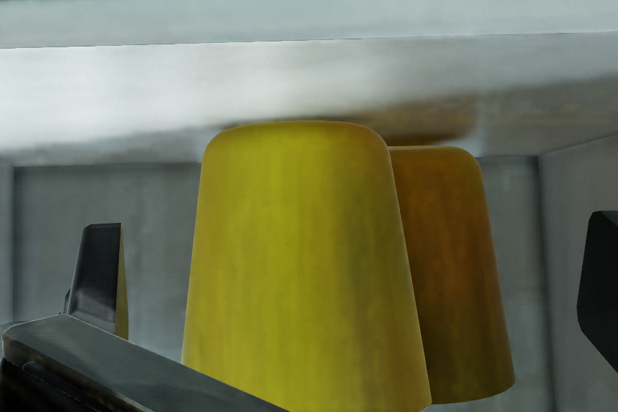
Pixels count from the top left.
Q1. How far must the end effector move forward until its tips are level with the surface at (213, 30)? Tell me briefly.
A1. About 1.5 centimetres along the axis.

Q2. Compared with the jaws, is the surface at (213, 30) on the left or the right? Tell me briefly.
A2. I'd say left.

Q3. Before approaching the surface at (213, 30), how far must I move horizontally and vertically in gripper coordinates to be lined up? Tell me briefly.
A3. You'd move 2.3 centimetres to the left and 3.5 centimetres up.

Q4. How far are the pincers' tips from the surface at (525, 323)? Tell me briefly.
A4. Estimated at 29.1 centimetres.

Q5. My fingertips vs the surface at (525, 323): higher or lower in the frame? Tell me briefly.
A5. In the frame, the fingertips appear higher than the surface at (525, 323).

